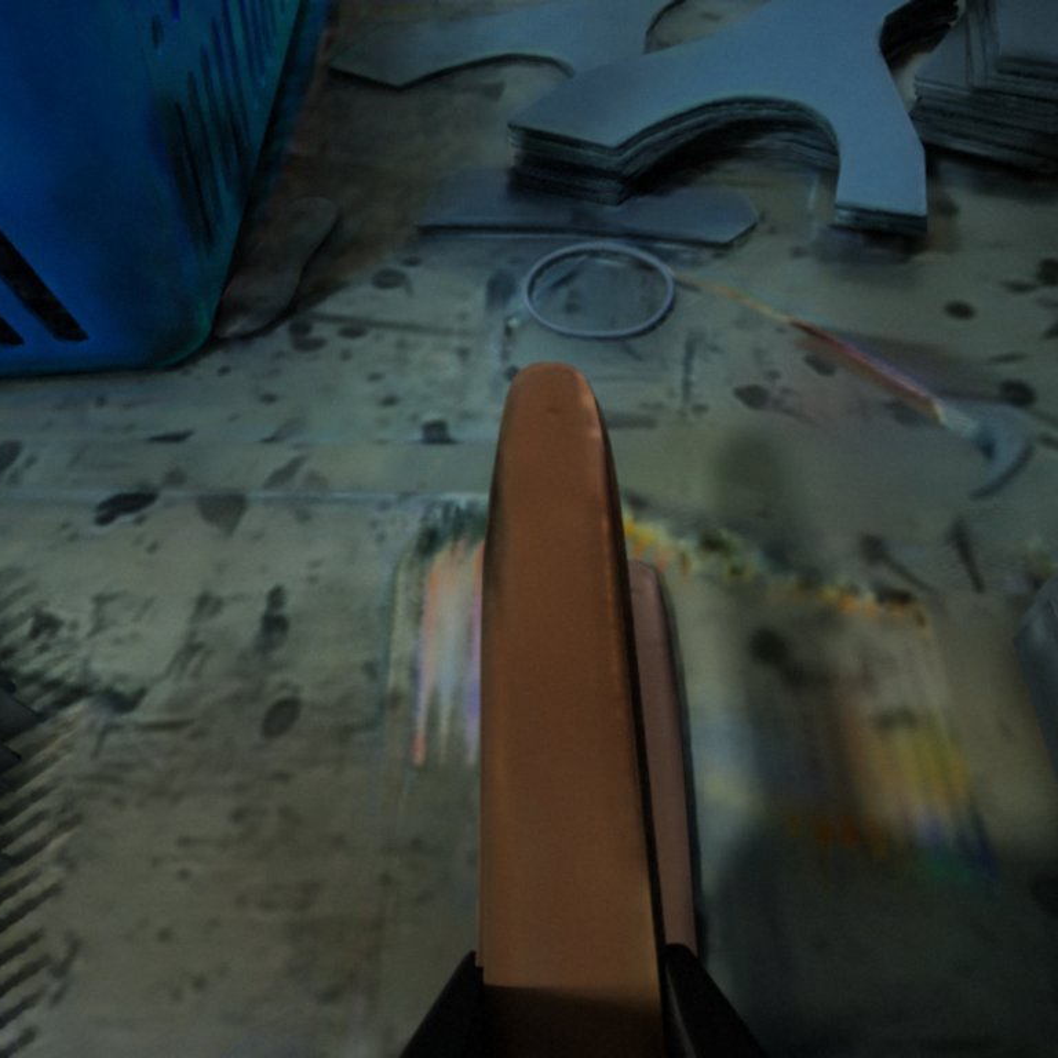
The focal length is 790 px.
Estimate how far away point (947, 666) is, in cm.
18.3
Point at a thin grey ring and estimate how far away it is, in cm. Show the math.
Location: (626, 252)
Endpoints: (522, 291), (674, 291)
Apparent size = 674 - 522 = 152 px
Real size: about 5.0 cm
Distance from the camera = focal length * real size / apparent size = 790 * 5.0 / 152 = 26.0 cm
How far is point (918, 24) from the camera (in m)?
0.342
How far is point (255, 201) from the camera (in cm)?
29.5
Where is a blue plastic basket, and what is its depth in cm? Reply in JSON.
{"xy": [75, 143], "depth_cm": 17.8}
